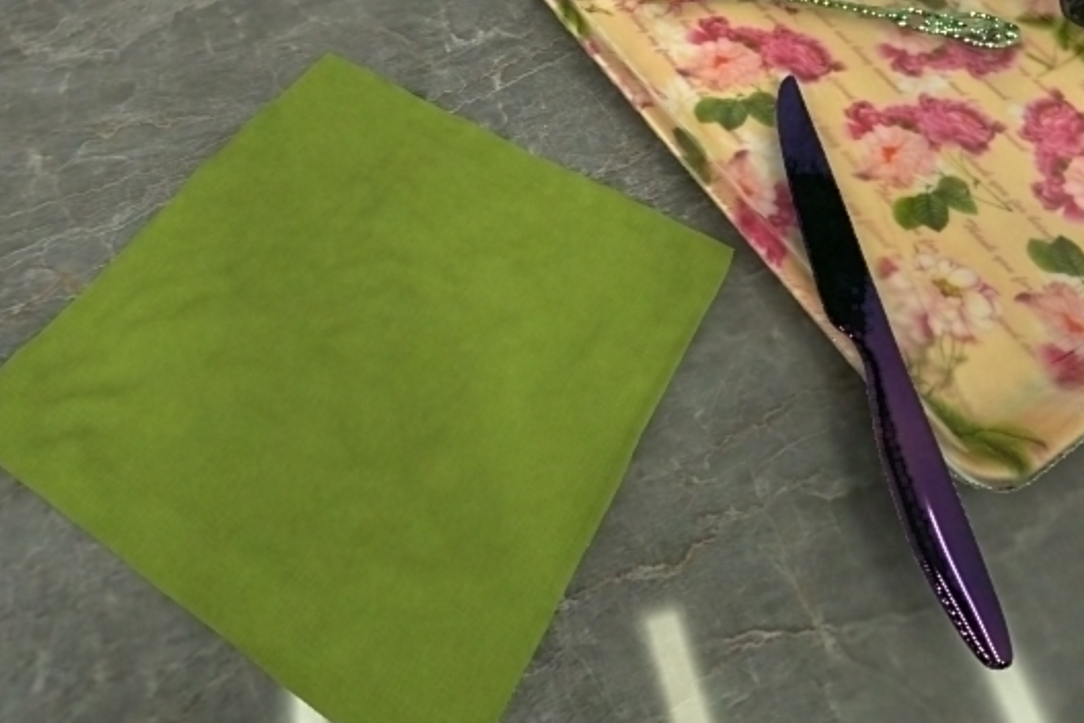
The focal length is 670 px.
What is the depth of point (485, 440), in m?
0.225
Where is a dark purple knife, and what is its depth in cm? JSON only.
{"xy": [838, 290], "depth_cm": 23.2}
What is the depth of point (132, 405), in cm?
22.9
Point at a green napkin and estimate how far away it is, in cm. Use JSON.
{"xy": [456, 436], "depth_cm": 22.5}
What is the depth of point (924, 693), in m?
0.195
